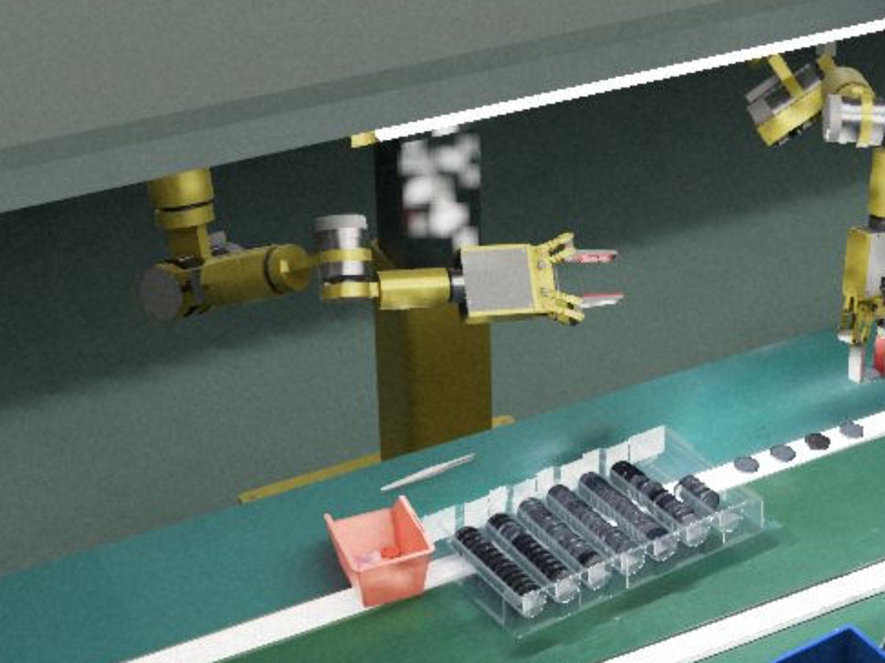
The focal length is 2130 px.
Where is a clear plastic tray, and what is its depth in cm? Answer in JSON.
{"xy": [572, 596], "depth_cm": 257.0}
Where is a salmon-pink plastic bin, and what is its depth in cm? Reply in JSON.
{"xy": [399, 576], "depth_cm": 256.6}
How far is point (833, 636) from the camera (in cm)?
246.0
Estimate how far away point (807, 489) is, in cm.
283.2
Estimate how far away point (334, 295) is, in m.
2.605
